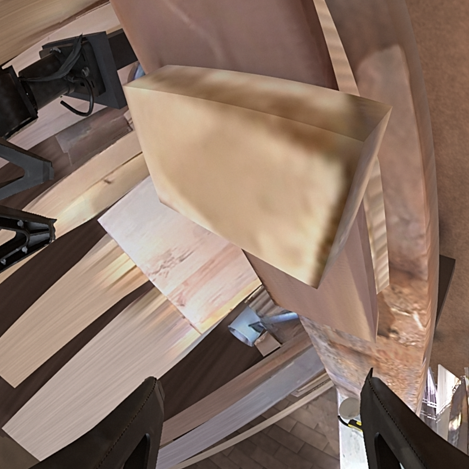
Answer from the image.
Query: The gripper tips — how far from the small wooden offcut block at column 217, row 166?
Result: roughly 10.2 centimetres
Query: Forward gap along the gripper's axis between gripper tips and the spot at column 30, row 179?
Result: 9.8 centimetres more.
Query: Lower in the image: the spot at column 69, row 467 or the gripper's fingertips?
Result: In the image, the spot at column 69, row 467 appears lower than the gripper's fingertips.
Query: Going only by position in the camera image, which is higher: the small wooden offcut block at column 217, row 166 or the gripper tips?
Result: The small wooden offcut block at column 217, row 166 is higher in the camera image.
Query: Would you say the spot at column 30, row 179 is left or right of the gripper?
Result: Left, judging by the image.
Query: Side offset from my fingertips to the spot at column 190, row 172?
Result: For the spot at column 190, row 172: 4.1 centimetres left.
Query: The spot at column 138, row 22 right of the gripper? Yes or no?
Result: no
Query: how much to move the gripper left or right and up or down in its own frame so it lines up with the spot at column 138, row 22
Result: The gripper should go 8.0 centimetres left and 14.8 centimetres up.
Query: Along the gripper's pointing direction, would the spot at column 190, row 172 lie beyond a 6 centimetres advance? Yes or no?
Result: yes
